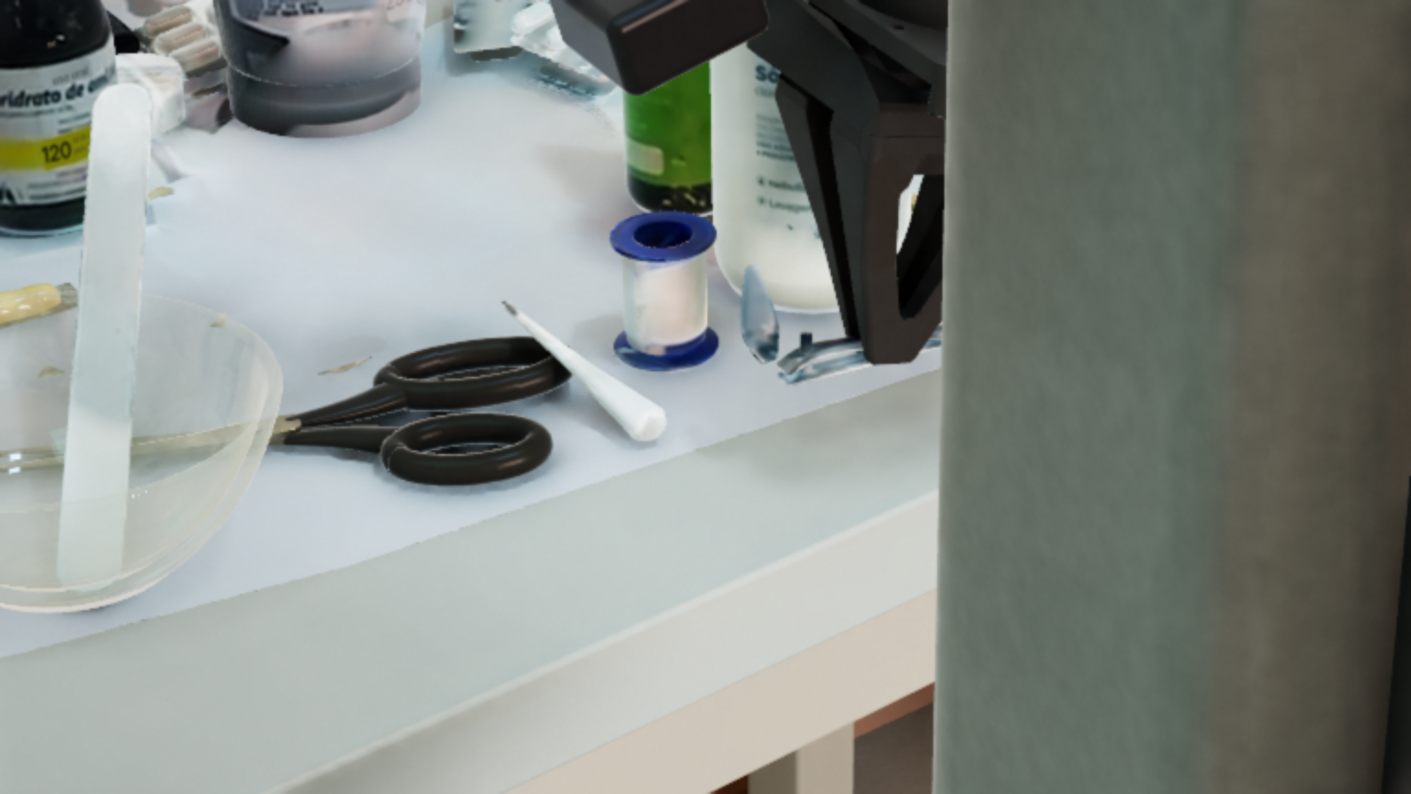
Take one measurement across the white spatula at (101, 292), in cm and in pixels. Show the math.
Physical span ≈ 1.7 cm
Edge pixels: (79, 291), (139, 296)
Span in pixels = √((139 - 79)² + (296 - 291)²) = 60 px
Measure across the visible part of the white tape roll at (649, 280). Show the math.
Physical span ≈ 4.7 cm
Edge pixels: (661, 211), (666, 373)
Span in pixels = √((666 - 661)² + (373 - 211)²) = 162 px
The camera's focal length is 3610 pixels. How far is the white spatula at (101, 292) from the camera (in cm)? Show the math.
Depth = focal length × physical span / span in pixels = 3610 × 1.7 / 60 = 102.3 cm
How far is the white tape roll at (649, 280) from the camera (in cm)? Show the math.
Depth = focal length × physical span / span in pixels = 3610 × 4.7 / 162 = 104.7 cm
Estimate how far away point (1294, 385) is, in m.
0.471
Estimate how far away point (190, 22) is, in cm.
120.6
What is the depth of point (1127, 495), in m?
0.499
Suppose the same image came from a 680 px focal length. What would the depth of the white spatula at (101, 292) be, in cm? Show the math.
Depth = focal length × physical span / span in pixels = 680 × 1.7 / 60 = 19.3 cm
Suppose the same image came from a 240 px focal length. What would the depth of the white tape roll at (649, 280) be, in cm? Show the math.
Depth = focal length × physical span / span in pixels = 240 × 4.7 / 162 = 7.0 cm
